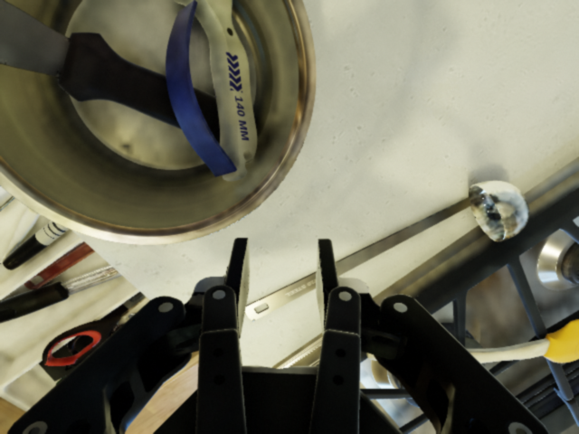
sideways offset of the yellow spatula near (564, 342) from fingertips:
Right by 30.3 cm
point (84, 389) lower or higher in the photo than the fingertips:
Lower
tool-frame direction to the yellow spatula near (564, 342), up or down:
Down
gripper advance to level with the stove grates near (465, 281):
12.2 cm
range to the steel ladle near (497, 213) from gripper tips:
27.5 cm
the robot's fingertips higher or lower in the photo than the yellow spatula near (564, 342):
Higher
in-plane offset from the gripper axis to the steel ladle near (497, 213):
Right by 21.0 cm, down by 7.1 cm
